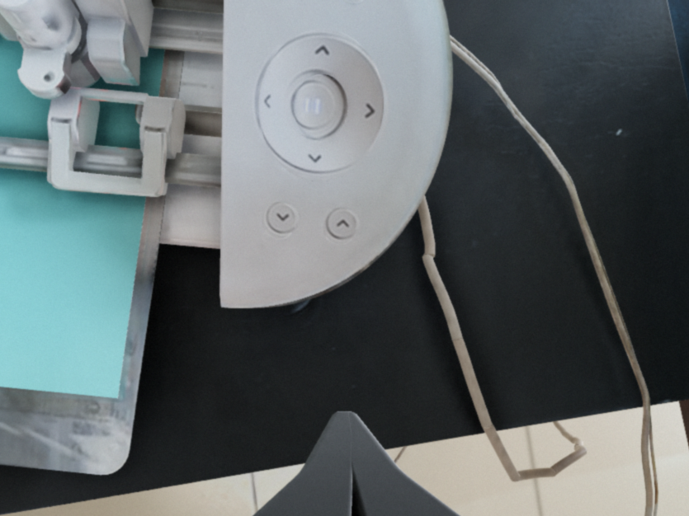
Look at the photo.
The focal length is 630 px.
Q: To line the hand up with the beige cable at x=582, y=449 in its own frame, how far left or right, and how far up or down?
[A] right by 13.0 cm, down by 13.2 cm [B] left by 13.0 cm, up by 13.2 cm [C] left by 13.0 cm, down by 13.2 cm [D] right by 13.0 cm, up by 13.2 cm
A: A
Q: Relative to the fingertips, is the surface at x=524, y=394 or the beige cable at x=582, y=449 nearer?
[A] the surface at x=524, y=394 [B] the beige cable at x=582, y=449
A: A
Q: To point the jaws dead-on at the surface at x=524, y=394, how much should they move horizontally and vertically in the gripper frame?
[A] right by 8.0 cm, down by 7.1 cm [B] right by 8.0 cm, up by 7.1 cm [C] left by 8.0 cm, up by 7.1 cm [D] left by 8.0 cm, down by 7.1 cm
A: A
